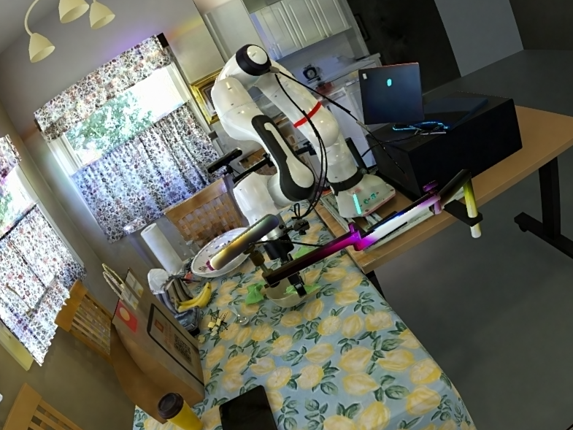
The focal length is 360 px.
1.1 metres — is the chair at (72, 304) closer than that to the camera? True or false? False
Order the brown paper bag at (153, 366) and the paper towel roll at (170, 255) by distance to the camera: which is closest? The brown paper bag
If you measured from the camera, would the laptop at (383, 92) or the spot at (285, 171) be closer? The spot at (285, 171)
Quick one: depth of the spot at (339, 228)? 1.33 metres
